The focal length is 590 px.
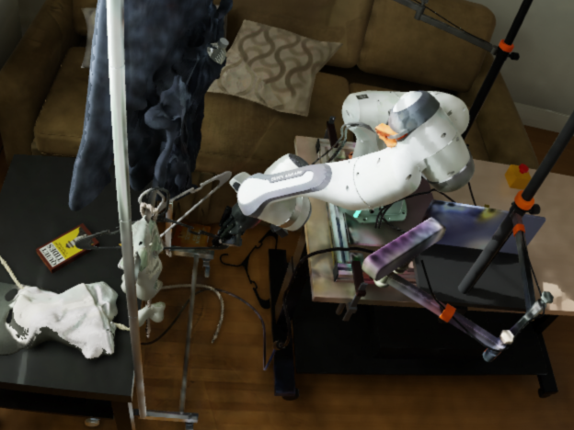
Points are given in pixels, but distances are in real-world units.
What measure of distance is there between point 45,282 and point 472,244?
127.5 cm

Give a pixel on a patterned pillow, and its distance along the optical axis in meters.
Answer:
(281,73), 2.271 meters

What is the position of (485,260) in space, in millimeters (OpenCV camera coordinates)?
(499, 106, 1423)

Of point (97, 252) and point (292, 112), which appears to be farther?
point (292, 112)

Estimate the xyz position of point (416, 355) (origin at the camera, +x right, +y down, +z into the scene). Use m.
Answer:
(0.483, 0.510, 2.101)

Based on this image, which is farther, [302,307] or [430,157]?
[302,307]

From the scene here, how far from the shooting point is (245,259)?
2441mm

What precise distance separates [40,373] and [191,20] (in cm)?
102.9

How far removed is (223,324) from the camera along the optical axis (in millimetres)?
2225

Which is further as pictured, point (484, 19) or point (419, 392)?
point (484, 19)

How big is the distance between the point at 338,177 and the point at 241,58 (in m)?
1.274

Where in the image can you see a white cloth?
(77,316)

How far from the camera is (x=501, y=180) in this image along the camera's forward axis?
6.517ft

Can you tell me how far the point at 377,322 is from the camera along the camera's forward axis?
2.098 m

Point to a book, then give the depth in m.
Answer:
[53, 256], 1.728 m

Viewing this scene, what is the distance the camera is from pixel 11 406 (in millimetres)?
1627

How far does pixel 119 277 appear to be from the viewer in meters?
1.750

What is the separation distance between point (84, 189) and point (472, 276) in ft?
3.381

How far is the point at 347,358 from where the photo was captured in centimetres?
207.9

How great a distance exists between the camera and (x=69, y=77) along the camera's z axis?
234.0 cm
